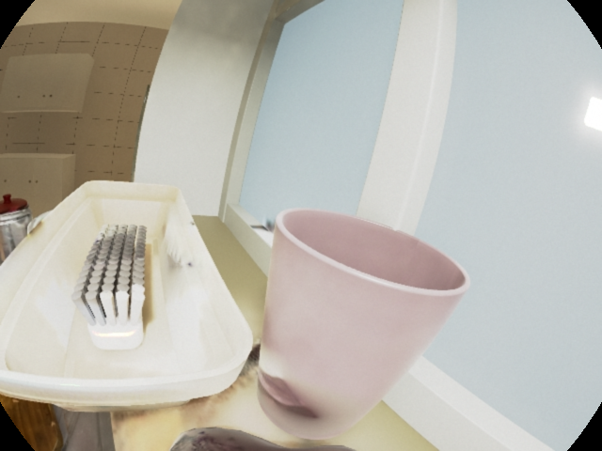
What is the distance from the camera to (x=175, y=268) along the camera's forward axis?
0.131 m

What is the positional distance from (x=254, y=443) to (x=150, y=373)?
64 mm

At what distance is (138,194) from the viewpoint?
20.4 centimetres

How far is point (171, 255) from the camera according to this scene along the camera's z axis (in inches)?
5.78

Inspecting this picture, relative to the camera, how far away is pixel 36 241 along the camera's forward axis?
69 millimetres

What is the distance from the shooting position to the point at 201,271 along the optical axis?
11.0cm

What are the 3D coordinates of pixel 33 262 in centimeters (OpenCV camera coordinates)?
(-13.2, 1.8, 6.4)

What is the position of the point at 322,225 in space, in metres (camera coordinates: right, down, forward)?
(0.009, 0.000, 0.105)

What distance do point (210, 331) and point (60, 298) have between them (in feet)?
0.305

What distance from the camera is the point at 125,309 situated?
0.085m

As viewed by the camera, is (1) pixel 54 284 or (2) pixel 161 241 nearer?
(1) pixel 54 284

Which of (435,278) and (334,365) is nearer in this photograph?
(334,365)

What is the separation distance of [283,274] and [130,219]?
214mm

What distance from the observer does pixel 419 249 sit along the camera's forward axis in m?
0.095

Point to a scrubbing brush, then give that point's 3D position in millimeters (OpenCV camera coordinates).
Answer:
[120,273], at (-91, 24, 96)

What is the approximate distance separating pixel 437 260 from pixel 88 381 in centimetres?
11.8

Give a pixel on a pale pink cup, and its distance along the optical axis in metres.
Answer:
(346, 293), 0.049 metres

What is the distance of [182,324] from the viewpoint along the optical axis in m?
0.099

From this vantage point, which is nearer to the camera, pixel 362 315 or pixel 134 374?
pixel 362 315
